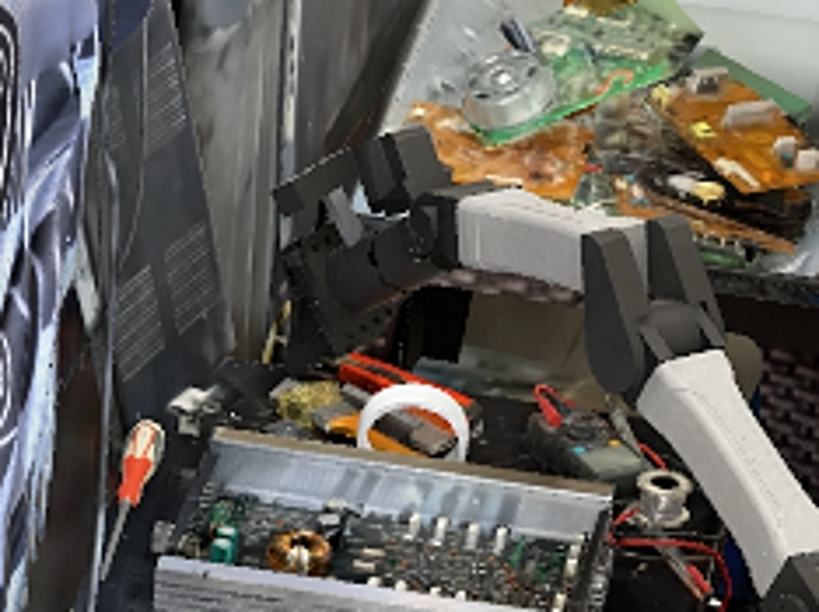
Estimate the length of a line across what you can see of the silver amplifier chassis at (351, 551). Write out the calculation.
Actual size ~ 35.2 cm
Edges: (158, 524), (605, 588)
Size in the image = sqrt((605 - 158)**2 + (588 - 524)**2) = 452 px
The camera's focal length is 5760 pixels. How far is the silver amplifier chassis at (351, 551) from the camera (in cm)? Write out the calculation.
Depth = focal length * actual size / size in the image = 5760 * 35.2 / 452 = 448.6 cm
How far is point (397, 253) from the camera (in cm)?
465.9
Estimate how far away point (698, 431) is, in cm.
438.6
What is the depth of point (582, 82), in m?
5.120
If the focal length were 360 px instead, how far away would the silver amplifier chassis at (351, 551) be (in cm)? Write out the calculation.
Depth = focal length * actual size / size in the image = 360 * 35.2 / 452 = 28.0 cm
